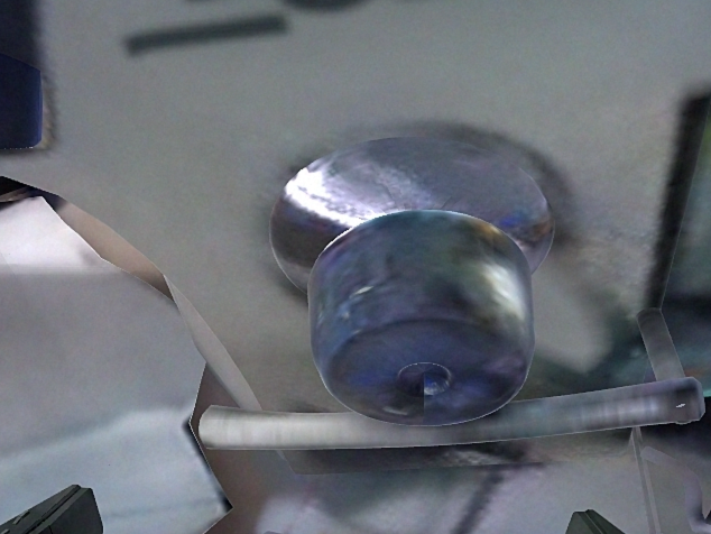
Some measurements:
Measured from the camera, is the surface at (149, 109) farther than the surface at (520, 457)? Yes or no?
No
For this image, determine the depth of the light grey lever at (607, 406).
20.8cm
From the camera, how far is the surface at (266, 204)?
20.3cm
